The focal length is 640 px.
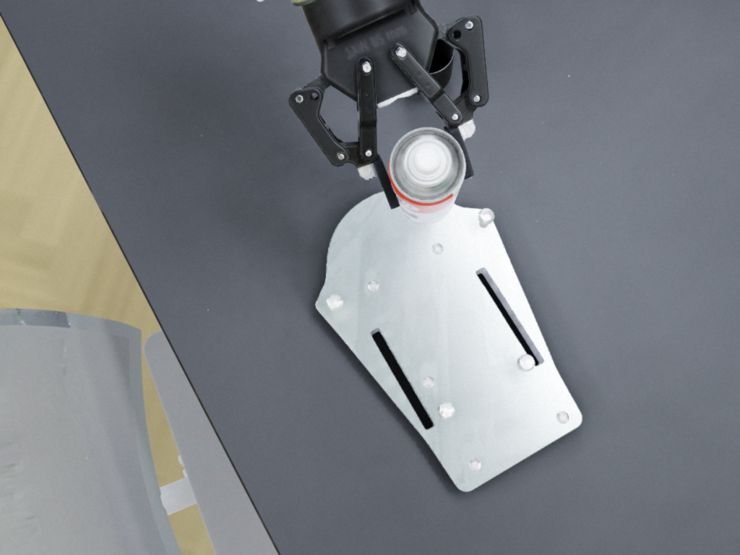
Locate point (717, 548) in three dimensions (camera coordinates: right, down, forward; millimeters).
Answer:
(294, 229, 538)

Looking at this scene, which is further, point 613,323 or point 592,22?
point 592,22

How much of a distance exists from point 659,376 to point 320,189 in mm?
364

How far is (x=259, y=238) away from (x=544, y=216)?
0.920ft

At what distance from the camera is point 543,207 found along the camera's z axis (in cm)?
62.1

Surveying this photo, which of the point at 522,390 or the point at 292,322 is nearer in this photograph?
the point at 522,390

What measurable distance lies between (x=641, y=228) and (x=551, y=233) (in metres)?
0.09

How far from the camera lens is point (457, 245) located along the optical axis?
0.60 meters

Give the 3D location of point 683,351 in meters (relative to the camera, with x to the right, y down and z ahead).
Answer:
(0.285, 0.067, 0.579)

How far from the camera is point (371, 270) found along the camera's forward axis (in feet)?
1.95

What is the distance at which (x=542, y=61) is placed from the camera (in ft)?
2.17

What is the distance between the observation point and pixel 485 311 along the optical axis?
0.58 meters

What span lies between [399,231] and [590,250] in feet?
0.60

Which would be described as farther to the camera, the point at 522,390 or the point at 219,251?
the point at 219,251

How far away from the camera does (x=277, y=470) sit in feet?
1.89

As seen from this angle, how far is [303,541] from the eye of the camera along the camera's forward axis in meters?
0.56

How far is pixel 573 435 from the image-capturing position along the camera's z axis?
1.862 feet
